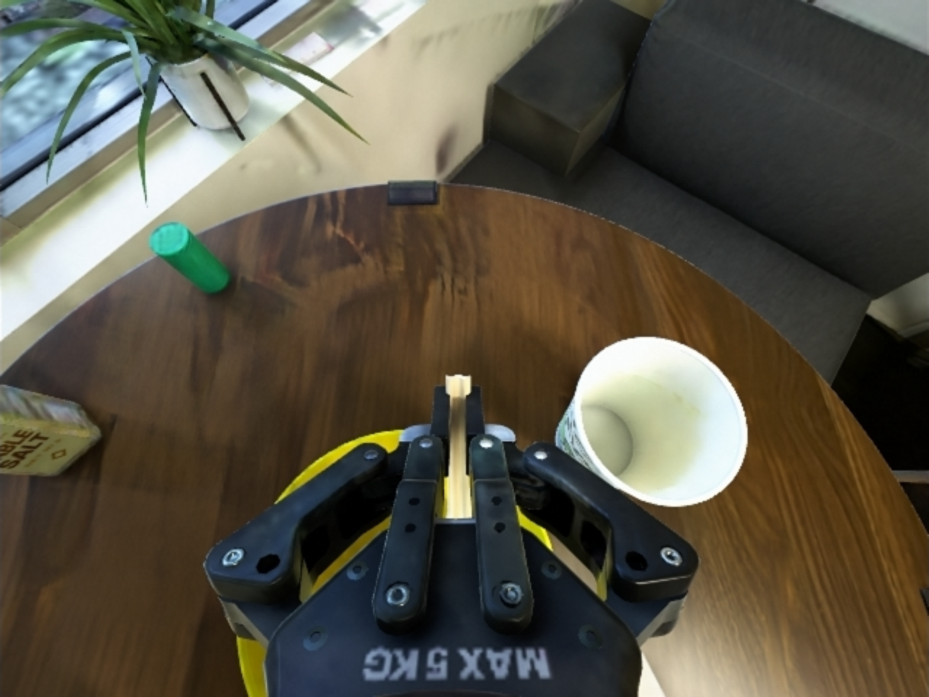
What's the sideways correction so the jaws line up with the white patterned paper cup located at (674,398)?
right 0.135 metres
What's the sideways correction so the jaws line up with the green cylinder block?
left 0.208 metres
would 0.4 metres of forward travel leave the gripper short of the green cylinder block
Answer yes or no.
no
